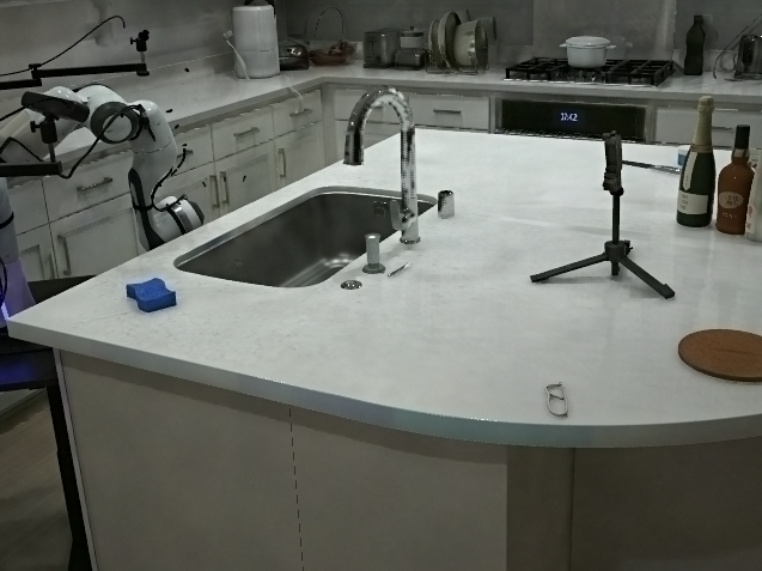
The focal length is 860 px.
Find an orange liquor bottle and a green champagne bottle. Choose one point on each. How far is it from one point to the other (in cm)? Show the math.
Orange liquor bottle: pixel (739, 190), depth ~ 201.9 cm
Green champagne bottle: pixel (699, 161), depth ~ 207.5 cm
Offset in the image plane ~ 10.6 cm
Depth offset = 207.5 - 201.9 = 5.6 cm
Straight-line distance = sqrt(offset in the image plane**2 + depth offset**2) = sqrt(10.6**2 + 5.6**2) = 12.0 cm
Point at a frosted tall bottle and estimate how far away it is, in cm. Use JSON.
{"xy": [759, 220], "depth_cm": 199.0}
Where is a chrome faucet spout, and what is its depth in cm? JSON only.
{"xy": [352, 132], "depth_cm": 184.2}
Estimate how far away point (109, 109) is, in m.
2.019
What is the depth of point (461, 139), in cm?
312.7
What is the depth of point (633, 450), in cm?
178.2
